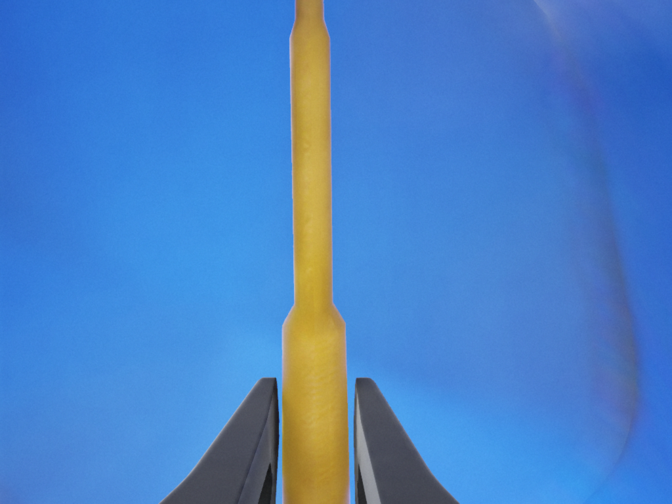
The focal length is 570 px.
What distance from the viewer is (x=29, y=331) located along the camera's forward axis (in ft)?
0.49

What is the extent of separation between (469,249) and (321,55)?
0.08 metres

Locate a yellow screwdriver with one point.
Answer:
[321,346]

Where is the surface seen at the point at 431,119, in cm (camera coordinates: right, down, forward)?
(2.3, -3.1, 13.6)

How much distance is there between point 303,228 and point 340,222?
5.4 cm

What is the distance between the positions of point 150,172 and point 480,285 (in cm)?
8.8

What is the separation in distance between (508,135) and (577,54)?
0.90 inches

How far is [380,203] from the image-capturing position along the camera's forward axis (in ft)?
0.47

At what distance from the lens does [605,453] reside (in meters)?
0.16

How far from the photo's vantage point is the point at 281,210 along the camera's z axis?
0.465 feet

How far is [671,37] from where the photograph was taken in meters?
0.10

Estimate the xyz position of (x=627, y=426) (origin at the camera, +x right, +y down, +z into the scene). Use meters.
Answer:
(0.080, 0.048, 0.157)

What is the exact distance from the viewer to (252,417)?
8.8 centimetres

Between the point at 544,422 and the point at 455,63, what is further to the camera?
the point at 544,422

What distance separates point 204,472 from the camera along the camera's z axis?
2.86 inches

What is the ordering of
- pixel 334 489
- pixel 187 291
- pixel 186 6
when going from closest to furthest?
pixel 334 489 < pixel 186 6 < pixel 187 291

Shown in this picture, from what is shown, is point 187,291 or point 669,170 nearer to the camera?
point 669,170

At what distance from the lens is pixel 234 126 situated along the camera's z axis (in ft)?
0.44
